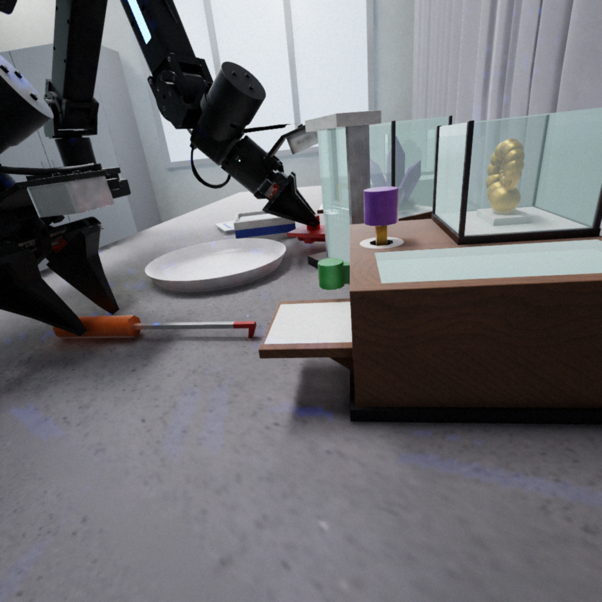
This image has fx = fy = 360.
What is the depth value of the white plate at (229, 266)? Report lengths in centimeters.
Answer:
approx. 49.7 cm
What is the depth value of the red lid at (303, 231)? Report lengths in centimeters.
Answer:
approx. 52.9 cm
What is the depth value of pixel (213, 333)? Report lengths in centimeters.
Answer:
approx. 32.4 cm
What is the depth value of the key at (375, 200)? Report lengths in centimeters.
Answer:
approx. 22.7 cm
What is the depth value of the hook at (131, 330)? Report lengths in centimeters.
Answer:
approx. 32.4 cm
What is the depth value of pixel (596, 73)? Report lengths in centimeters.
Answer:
approx. 35.5 cm
